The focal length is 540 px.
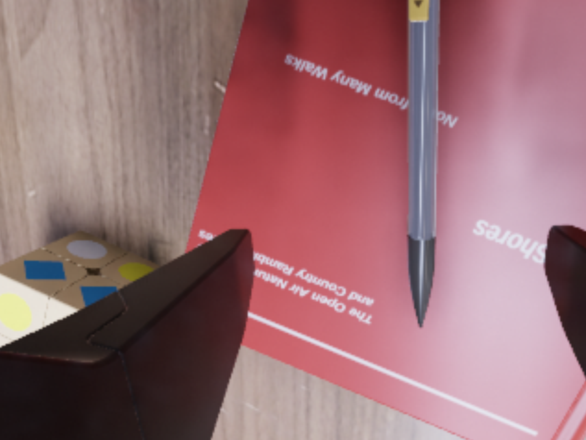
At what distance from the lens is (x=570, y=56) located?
0.460ft

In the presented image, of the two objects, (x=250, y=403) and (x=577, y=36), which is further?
(x=250, y=403)

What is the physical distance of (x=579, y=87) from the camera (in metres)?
0.141

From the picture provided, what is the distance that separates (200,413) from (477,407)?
0.124 meters

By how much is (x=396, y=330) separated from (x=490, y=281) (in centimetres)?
3.6

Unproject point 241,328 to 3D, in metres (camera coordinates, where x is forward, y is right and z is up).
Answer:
(0.103, -0.009, -0.020)

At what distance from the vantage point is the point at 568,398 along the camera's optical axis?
167 mm

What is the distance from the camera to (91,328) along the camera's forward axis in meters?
0.070

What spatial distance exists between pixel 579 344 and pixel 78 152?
212 millimetres

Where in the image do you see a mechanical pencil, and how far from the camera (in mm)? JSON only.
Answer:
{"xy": [426, 19], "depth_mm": 138}

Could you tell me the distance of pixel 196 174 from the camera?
22.7cm

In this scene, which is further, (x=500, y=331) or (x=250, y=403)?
(x=250, y=403)

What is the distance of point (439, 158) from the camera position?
0.159m

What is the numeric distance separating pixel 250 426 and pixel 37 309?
0.108 meters

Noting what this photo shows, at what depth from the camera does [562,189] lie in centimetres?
15.0

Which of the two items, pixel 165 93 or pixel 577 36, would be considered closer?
pixel 577 36

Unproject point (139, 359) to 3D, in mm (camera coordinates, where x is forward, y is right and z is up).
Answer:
(68, -18, -17)

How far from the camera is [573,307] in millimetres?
93
